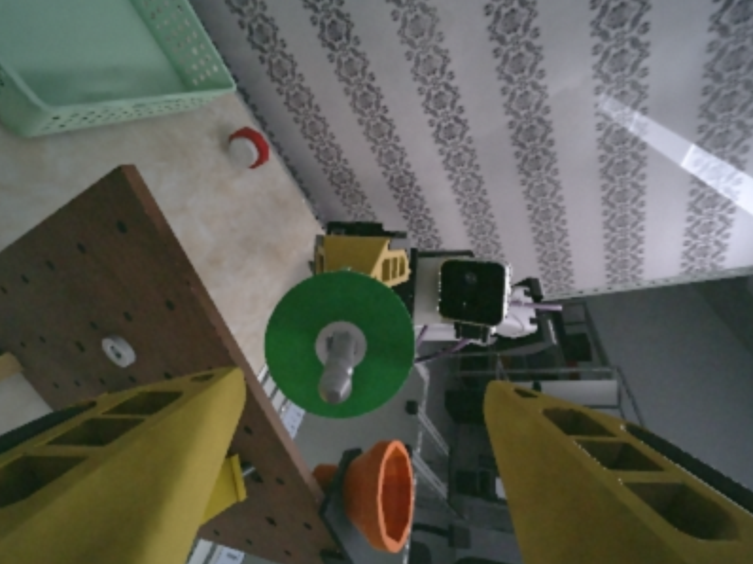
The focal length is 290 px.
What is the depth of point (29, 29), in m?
0.306
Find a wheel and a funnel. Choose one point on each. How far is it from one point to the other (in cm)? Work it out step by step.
Wheel: at (288, 354), depth: about 9.8 cm
Funnel: at (379, 519), depth: about 15.4 cm
Difference across the image: about 11.0 cm
Depth difference = 15.4 - 9.8 = 5.6 cm
Straight-line distance = sqrt(difference across the image^2 + depth difference^2) = sqrt(11.0^2 + 5.6^2) = 12.3 cm
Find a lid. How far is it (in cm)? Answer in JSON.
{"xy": [243, 146], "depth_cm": 48.0}
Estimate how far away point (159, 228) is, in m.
0.121
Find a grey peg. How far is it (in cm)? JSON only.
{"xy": [341, 381], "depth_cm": 6.8}
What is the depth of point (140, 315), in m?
0.149
